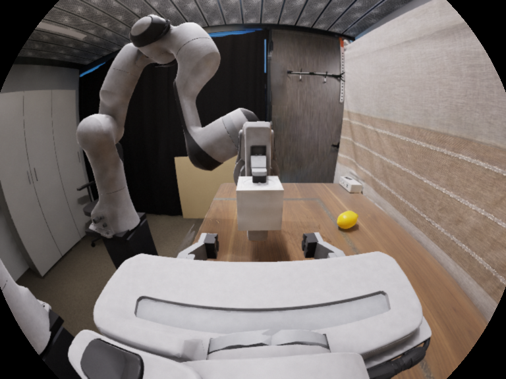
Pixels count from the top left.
Along the gripper's pointing direction, how far is the fingertip plane from the point at 188,75? Measure in metres. Roughly is fine.
0.29
The small white block near 268,200 within 0.04 m of the fingers' ends? (yes/no)
no
how much further forward from fingertips to the point at 249,205
Measure in metres. Roughly is fine.
0.05
Is the point at 188,75 left or right of the robot hand?
left
How far ahead of your fingertips is the point at 260,174, counting only the way the gripper faces? Measure in metres. Roughly is fine.
0.07
Could you tell me the side and height adjustment to line the gripper up with the point at 249,205? Measure in metres. Roughly is fine. Use signs: + is right and down.
-0.01, -0.01
